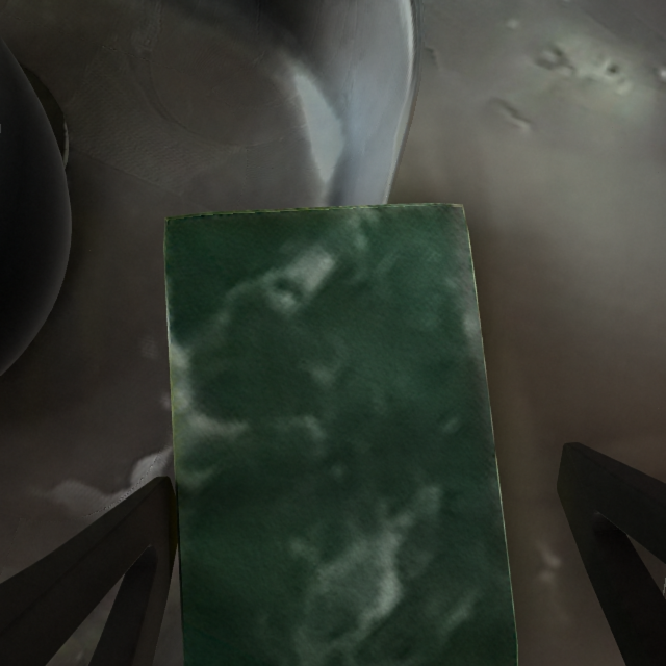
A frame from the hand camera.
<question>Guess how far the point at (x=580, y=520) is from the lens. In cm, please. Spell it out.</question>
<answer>ten centimetres</answer>
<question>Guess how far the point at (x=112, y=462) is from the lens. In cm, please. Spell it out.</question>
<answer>twenty-two centimetres</answer>
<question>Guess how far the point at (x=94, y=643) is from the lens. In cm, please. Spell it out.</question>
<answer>twenty centimetres</answer>
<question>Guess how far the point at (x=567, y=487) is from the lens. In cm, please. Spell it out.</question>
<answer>ten centimetres</answer>
